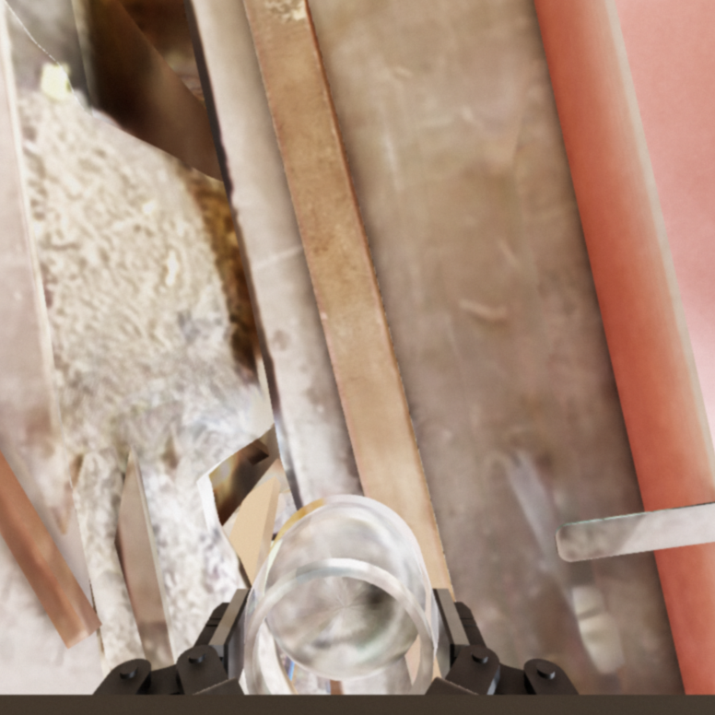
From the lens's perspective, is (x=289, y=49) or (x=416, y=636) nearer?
(x=416, y=636)

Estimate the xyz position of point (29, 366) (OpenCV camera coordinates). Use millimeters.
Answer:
(-260, 6, 332)

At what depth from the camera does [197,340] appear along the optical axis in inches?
13.06

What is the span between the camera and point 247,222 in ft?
0.996

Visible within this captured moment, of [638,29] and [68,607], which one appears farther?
[68,607]

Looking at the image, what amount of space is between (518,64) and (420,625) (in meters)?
0.342

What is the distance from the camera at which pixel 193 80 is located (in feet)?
1.945

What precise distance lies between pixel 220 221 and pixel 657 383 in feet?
1.072

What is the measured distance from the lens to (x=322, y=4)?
0.293 metres

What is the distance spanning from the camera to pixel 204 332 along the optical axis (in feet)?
1.091

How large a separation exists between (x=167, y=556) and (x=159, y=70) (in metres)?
0.555

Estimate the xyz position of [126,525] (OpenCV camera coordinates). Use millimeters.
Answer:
(-174, 126, 317)

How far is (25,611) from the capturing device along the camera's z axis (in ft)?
1.069

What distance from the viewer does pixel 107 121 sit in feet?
1.248

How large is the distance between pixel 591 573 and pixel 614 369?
14.9cm

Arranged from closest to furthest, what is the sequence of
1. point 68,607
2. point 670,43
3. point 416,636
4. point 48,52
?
point 416,636 < point 670,43 < point 68,607 < point 48,52

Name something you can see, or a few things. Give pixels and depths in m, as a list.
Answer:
- long wooden strip [324, 215]: 0.286 m

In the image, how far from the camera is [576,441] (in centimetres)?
30.2
